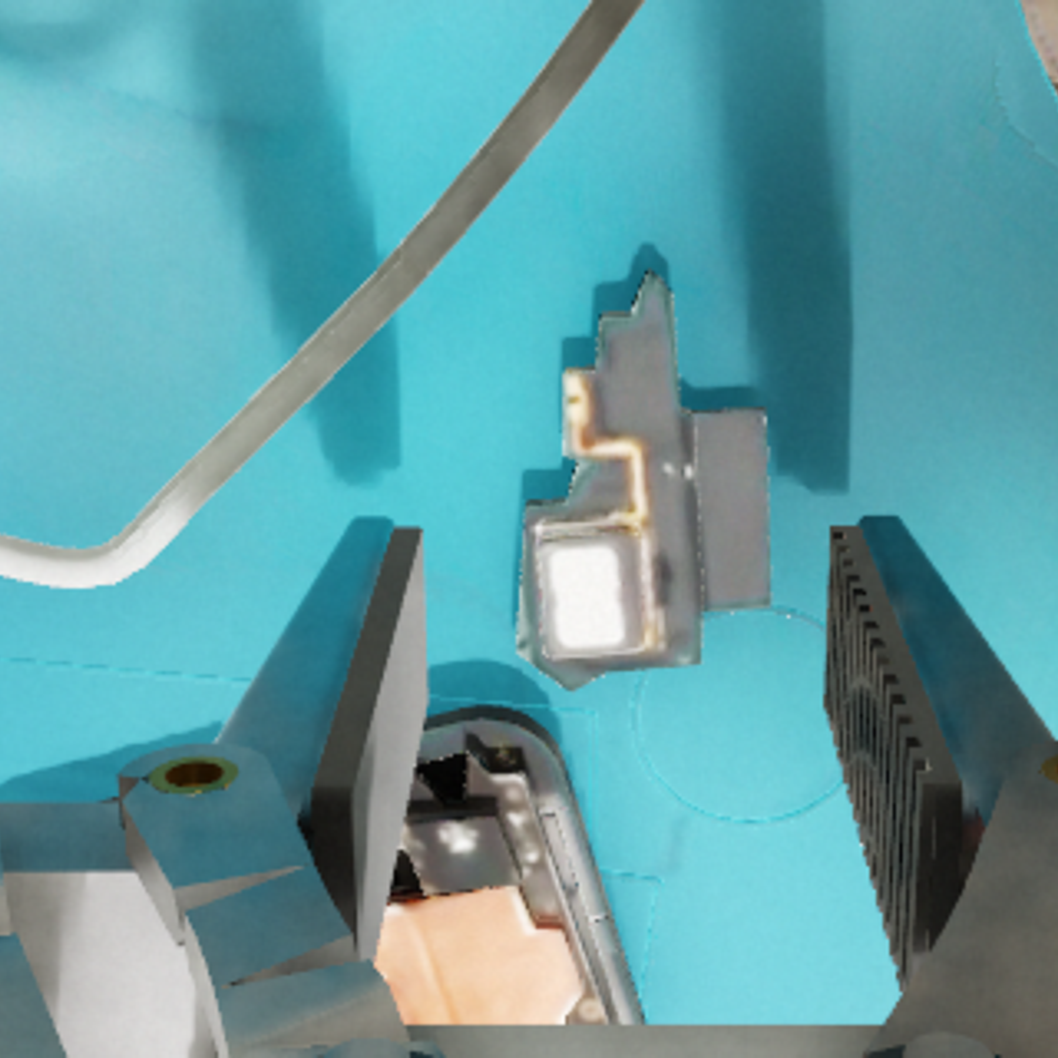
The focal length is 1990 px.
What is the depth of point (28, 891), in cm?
13.3
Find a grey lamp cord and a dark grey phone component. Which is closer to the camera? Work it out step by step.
Grey lamp cord: pixel (563, 81), depth ≈ 16.4 cm
Dark grey phone component: pixel (692, 474), depth ≈ 22.1 cm
Depths: 16.4 < 22.1
Closer: grey lamp cord
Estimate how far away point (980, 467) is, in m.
0.225
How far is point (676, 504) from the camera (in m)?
0.222
